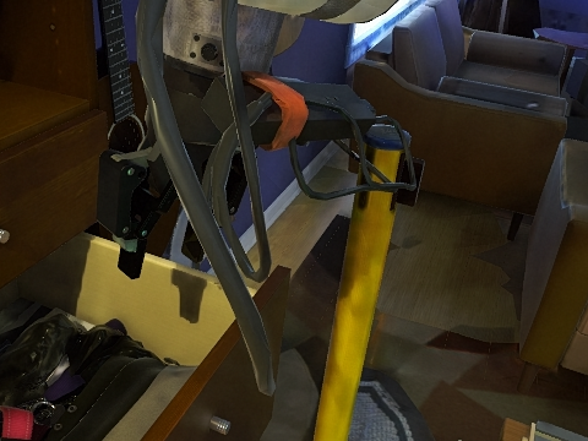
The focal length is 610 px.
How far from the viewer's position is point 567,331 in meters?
1.655

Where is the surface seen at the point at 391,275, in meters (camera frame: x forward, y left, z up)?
(2.371, -0.376, -0.211)

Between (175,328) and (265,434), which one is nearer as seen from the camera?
(175,328)

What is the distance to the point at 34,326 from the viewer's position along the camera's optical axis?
2.139 feet

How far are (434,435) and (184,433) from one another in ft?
4.544

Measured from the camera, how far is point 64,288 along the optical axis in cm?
74.4

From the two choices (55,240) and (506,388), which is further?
(506,388)

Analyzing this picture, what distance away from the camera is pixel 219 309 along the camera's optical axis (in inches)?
25.93

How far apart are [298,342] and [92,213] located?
139.0 centimetres

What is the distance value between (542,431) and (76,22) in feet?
1.997

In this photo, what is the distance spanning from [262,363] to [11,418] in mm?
518

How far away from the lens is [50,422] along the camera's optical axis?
0.615m

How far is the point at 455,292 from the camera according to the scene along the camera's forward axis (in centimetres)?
231.4

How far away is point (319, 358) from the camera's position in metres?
1.921

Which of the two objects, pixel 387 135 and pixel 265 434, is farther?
pixel 265 434

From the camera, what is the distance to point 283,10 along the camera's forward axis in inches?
13.02

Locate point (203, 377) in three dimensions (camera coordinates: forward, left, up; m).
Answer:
(0.494, 0.074, -0.129)
